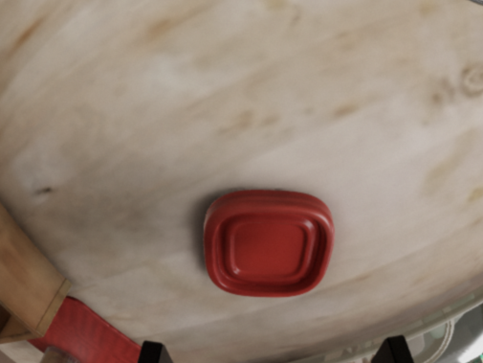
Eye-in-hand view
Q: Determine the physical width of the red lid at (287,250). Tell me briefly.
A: About 6.5 cm across.
